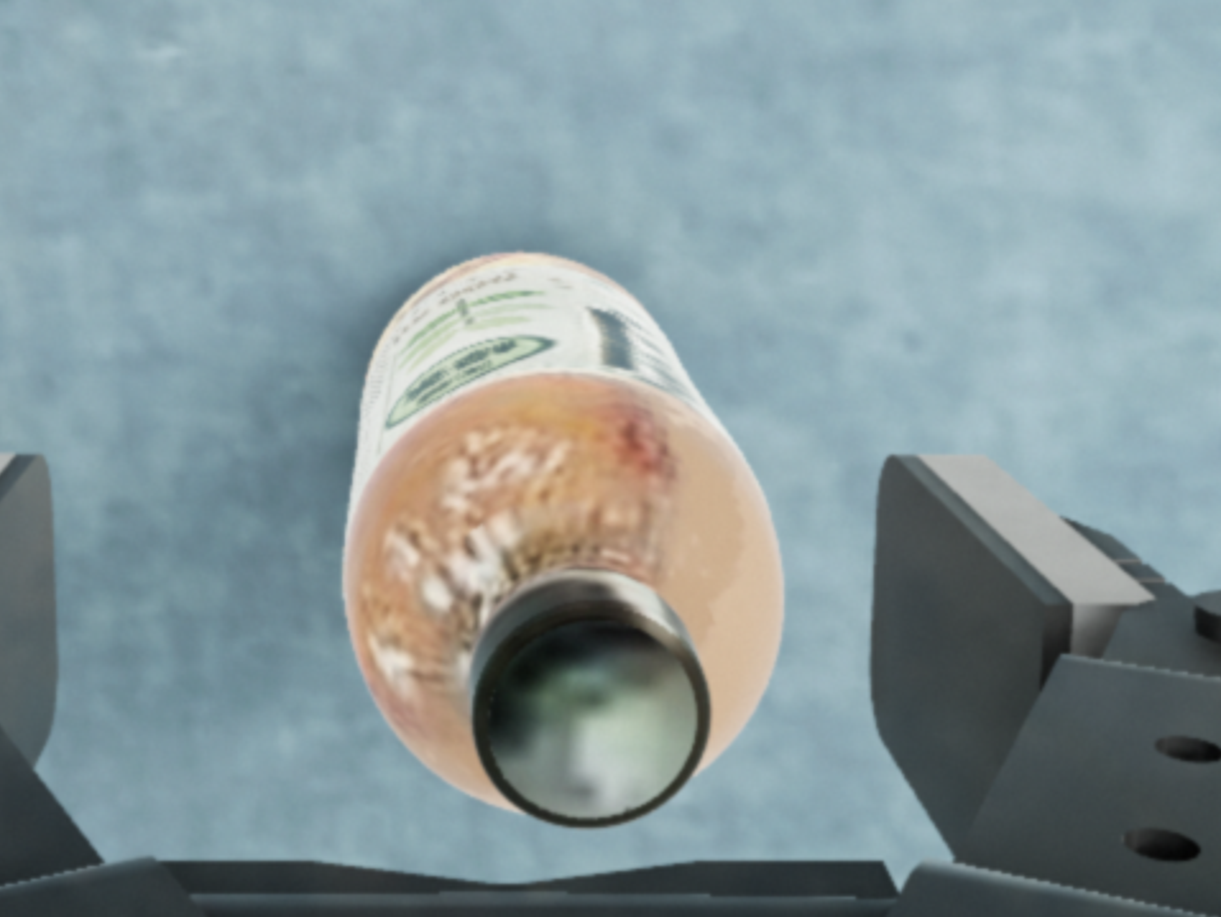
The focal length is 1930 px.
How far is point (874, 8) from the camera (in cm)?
40.5
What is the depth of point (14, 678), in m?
0.132
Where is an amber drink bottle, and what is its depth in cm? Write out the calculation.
Position in the image: (555, 409)
Edges: (342, 564), (758, 484)
Size in the image = sqrt((758 - 342)^2 + (564 - 484)^2) = 424 px
Actual size ≈ 6.1 cm
Distance = focal length * actual size / size in the image = 1930 * 6.1 / 424 = 27.8 cm
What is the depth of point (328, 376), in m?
0.419
